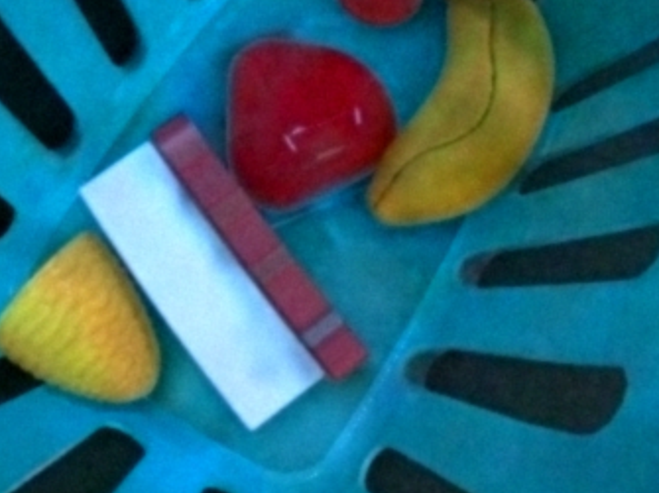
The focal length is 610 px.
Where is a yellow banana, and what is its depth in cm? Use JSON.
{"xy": [427, 179], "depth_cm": 15.5}
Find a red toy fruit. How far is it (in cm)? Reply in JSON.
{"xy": [284, 130], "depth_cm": 15.8}
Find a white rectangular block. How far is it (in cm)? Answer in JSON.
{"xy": [235, 330], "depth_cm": 13.0}
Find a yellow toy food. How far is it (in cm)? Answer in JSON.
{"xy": [81, 330], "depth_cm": 12.4}
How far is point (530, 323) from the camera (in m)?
0.13
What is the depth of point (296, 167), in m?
0.16
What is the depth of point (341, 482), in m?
0.15
